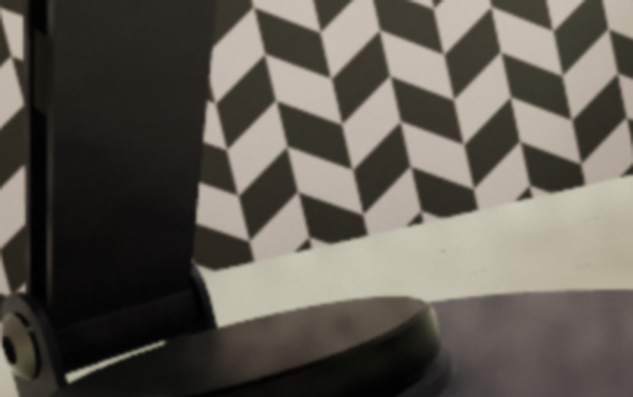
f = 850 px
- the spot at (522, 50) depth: 370 mm.
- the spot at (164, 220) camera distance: 88 mm.
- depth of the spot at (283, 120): 374 mm.
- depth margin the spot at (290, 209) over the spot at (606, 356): 309 mm.
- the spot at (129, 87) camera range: 79 mm.
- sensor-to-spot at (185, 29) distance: 80 mm.
